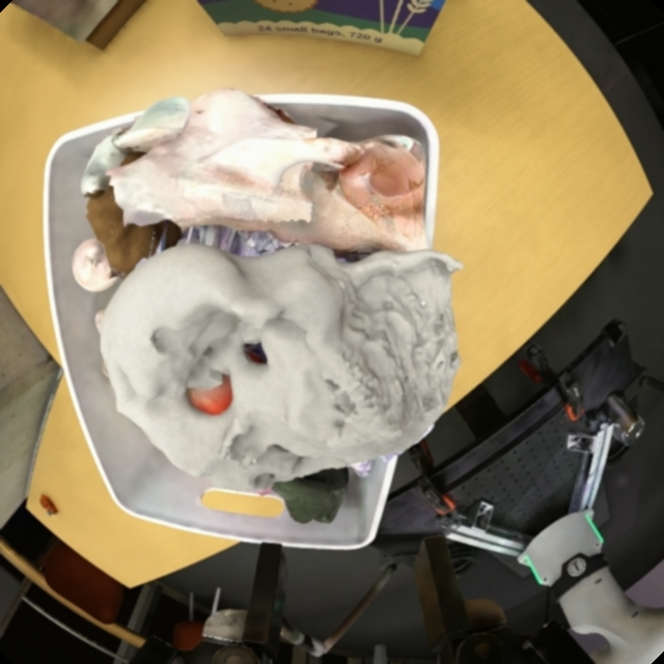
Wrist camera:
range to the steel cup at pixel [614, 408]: 0.380 m
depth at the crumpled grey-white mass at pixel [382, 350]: 0.155 m
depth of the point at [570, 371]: 0.389 m
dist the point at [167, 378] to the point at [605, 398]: 0.633 m
